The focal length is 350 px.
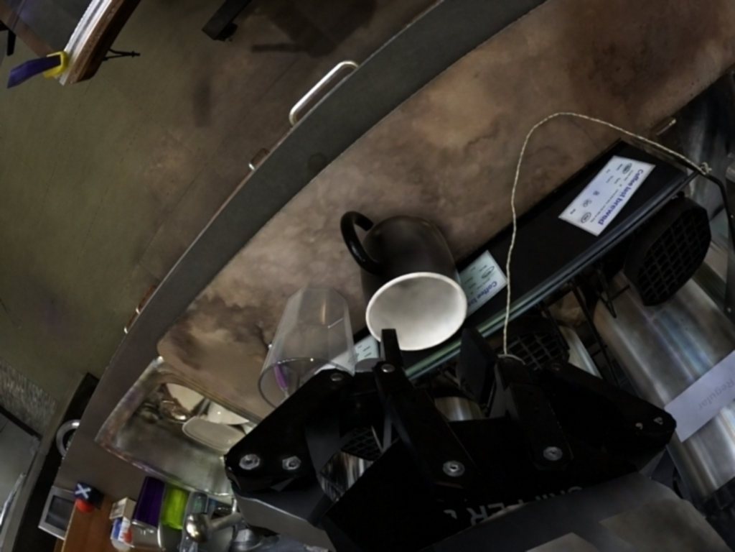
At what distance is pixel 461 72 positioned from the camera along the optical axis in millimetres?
250

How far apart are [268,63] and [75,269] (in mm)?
1371

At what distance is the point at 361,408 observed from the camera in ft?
0.38

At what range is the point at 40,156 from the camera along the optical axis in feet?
3.19

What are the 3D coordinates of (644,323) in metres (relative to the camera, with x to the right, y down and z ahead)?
(0.303, 0.052, 0.296)

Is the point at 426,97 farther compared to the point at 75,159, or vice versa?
the point at 75,159

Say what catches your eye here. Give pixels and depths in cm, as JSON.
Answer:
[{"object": "black mug", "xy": [425, 313], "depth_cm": 32.5}, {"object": "small dark block", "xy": [85, 491], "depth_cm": 88.1}, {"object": "drip tray grid", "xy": [698, 243], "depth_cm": 23.1}]

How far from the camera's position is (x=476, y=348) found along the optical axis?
0.476 ft

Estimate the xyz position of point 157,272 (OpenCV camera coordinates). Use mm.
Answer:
(-936, -14, 1362)

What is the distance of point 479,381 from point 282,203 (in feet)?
0.81

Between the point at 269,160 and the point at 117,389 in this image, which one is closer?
the point at 269,160

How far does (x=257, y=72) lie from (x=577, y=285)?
1.06m

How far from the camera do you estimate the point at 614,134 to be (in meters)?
0.28

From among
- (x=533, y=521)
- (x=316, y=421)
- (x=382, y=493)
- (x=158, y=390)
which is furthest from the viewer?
(x=158, y=390)

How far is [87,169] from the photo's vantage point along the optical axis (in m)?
1.05

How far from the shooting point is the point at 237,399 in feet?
1.62

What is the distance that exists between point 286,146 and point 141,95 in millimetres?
1097

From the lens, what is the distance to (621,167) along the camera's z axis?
258 mm
